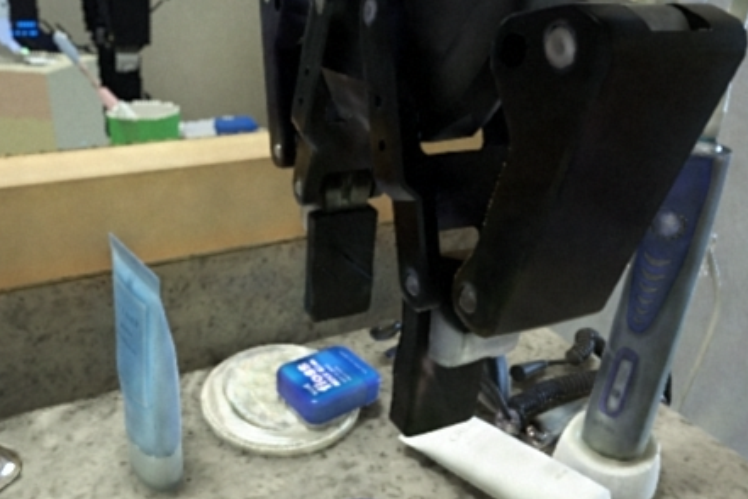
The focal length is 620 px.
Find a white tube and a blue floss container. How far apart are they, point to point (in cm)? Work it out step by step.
White tube: at (491, 462), depth: about 29.6 cm
Blue floss container: at (316, 375), depth: about 34.8 cm
Offset across the image: about 8.7 cm
Depth offset = 34.8 - 29.6 = 5.2 cm
Straight-line distance = sqrt(offset across the image^2 + depth offset^2) = sqrt(8.7^2 + 5.2^2) = 10.1 cm
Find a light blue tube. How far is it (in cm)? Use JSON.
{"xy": [155, 353], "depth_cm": 26.7}
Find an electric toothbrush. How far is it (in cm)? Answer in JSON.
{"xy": [635, 377], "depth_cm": 27.7}
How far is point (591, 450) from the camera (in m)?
0.303
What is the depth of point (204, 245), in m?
0.359
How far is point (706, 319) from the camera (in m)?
0.678
